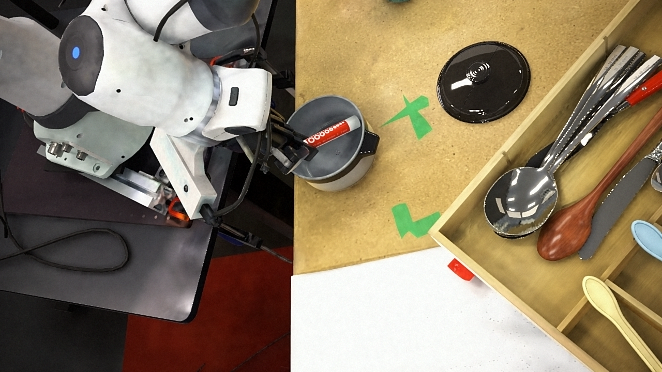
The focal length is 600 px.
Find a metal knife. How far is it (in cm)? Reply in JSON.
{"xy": [598, 223], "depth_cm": 56.3}
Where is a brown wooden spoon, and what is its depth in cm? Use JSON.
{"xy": [576, 218], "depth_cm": 56.5}
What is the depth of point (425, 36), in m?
0.871
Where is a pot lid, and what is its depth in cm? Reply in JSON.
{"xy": [478, 89], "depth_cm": 78.5}
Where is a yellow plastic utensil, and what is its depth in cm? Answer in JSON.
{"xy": [606, 299], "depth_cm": 50.9}
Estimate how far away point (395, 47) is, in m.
0.887
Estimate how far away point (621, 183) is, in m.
0.566
